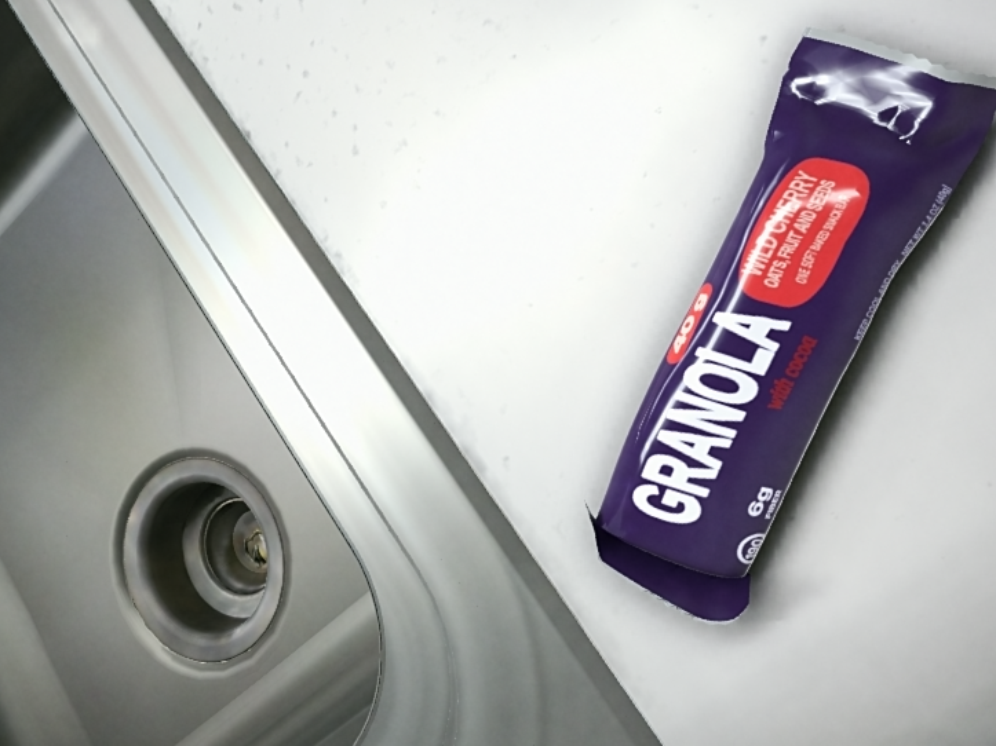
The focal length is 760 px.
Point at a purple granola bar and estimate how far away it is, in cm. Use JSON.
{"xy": [798, 270], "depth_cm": 17.8}
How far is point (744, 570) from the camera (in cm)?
18.7
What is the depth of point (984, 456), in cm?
18.1
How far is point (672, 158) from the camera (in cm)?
20.7
